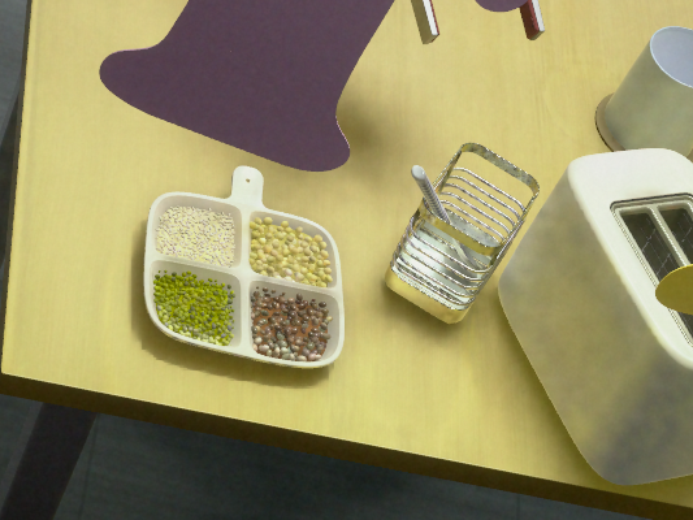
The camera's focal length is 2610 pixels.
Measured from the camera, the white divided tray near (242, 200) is 2.09m away.
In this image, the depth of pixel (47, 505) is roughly 2.13m.
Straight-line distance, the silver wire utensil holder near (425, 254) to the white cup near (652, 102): 0.32m.
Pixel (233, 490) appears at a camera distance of 2.90m.
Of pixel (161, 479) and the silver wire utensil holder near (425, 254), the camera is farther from pixel (161, 479).
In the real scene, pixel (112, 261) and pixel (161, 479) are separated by 0.87m, point to point.
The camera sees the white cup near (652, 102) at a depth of 2.28m.
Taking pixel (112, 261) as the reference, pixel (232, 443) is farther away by 0.91m.
